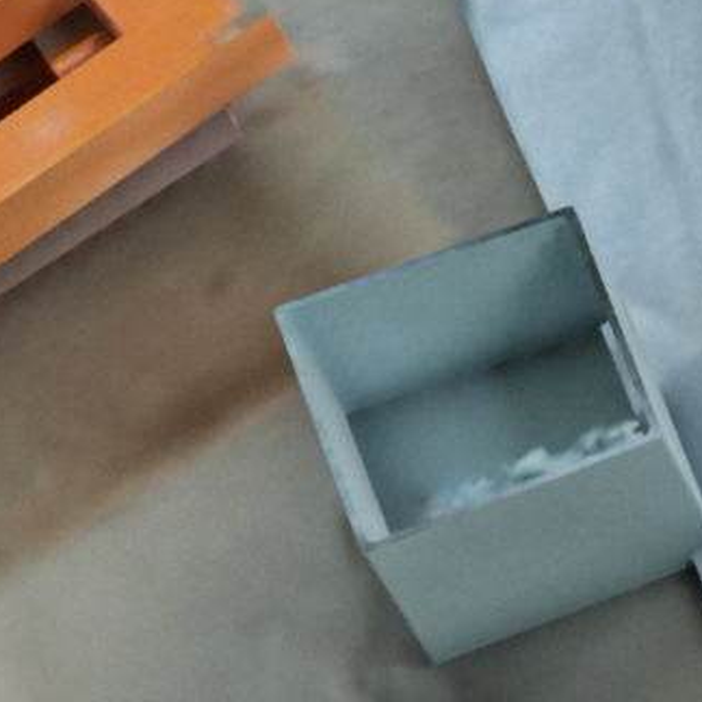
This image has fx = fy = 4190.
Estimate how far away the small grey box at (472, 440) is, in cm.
75.5
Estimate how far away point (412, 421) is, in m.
0.81
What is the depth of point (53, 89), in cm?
86.3
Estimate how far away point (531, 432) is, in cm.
79.1
